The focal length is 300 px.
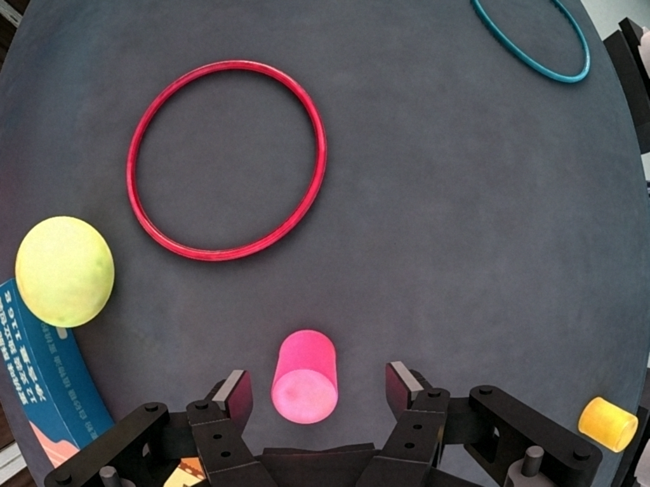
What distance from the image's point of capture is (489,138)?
0.584 ft

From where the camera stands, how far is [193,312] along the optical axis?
17.0 cm

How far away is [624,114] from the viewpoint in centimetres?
18.6

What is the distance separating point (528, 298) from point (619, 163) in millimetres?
178

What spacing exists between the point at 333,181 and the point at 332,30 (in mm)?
114

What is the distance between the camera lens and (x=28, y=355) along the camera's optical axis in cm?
12.1

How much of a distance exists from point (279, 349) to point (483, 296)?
0.430 ft

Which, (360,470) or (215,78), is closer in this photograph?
(360,470)

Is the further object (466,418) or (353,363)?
(353,363)

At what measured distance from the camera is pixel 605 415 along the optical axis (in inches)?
5.92

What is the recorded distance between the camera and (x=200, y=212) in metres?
0.171

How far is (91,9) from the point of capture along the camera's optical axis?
173mm

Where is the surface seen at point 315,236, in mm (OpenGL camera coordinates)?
(-6, 4, -173)

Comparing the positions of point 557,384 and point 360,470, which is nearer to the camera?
point 360,470

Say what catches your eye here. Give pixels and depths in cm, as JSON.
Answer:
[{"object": "yellow ball", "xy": [70, 250], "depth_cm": 11.8}, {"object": "yellow cup", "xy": [598, 415], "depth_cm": 15.7}, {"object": "teal ring", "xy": [484, 16], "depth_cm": 17.8}, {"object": "red ring", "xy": [311, 108], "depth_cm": 16.9}, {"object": "pink cup", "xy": [316, 376], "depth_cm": 11.7}]

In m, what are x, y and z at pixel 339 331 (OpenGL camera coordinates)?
(0.008, -0.051, -0.172)

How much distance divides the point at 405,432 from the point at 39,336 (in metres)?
0.222

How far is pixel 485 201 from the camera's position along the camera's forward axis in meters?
0.177
